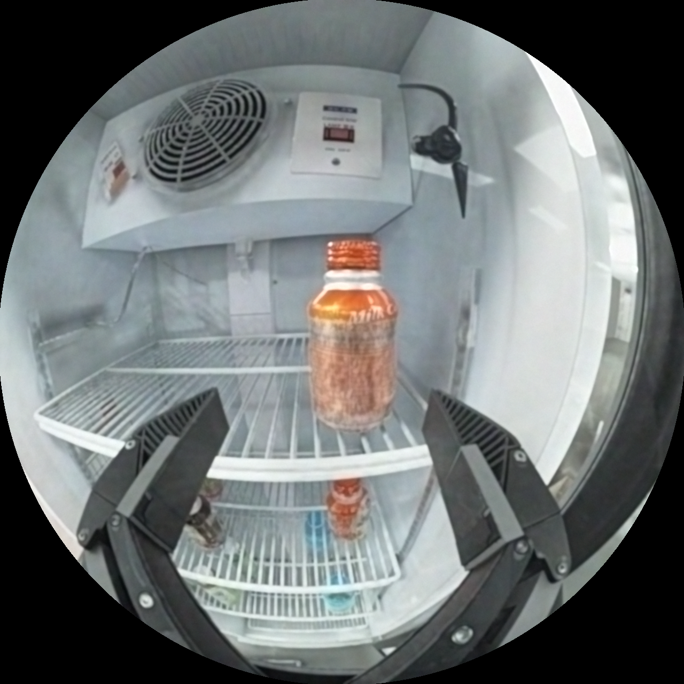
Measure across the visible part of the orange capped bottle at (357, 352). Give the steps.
Physical size ≈ 5.9 cm
Opposite edges: (308, 352), (396, 352)
Size in pixels = 396 - 308 = 88 px
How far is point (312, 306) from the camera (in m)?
0.146
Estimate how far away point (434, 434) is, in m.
0.090
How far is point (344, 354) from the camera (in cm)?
14.1
